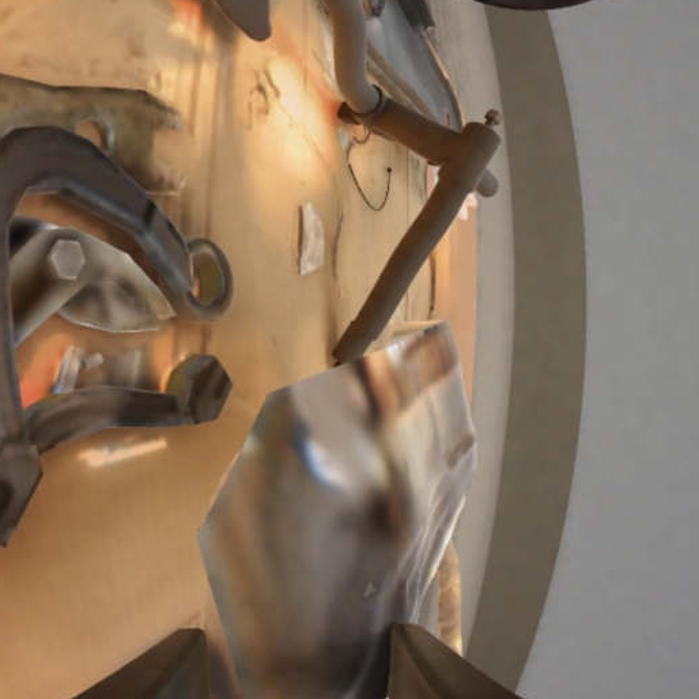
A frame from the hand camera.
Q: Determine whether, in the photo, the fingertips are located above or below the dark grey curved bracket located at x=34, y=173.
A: Below.
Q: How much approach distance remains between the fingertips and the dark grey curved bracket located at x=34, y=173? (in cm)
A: 5.6 cm.
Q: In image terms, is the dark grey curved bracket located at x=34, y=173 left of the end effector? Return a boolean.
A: True
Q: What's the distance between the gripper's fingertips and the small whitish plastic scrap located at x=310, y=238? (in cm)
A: 26.5 cm.
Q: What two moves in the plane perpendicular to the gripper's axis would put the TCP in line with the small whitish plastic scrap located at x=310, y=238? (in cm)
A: 0.9 cm to the right and 10.9 cm up.
